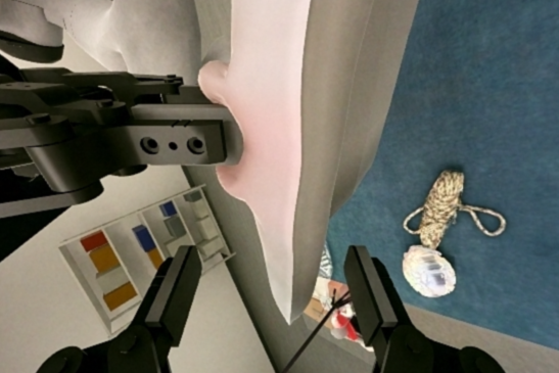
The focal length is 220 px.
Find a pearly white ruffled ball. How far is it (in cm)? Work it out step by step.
Location: (429, 281)
Edges: (411, 286), (443, 257)
Span in pixels = sqrt((443 - 411)^2 + (286 - 257)^2) = 43 px
Real span ≈ 9.3 cm
Distance from the camera = focal length * real span / span in pixels = 220 * 9.3 / 43 = 47.6 cm
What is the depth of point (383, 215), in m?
0.58
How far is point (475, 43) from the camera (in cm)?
34.8
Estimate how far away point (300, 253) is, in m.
0.09
